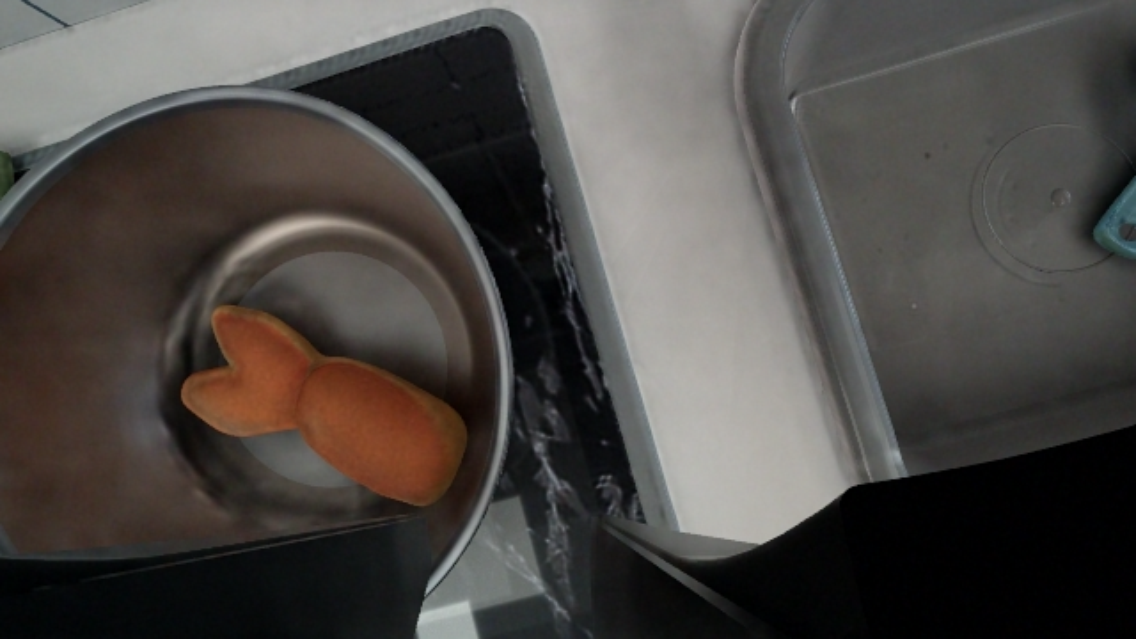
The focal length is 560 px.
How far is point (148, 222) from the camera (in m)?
0.142
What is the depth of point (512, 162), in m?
0.160
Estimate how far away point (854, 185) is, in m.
0.221
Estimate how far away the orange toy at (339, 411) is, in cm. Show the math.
True size ≈ 6.7 cm
Endpoints: (227, 365), (461, 461)
Apparent size = √((461 − 227)² + (461 − 365)²) = 253 px
Depth = focal length × true size ÷ apparent size = 560 × 6.7 ÷ 253 = 14.8 cm
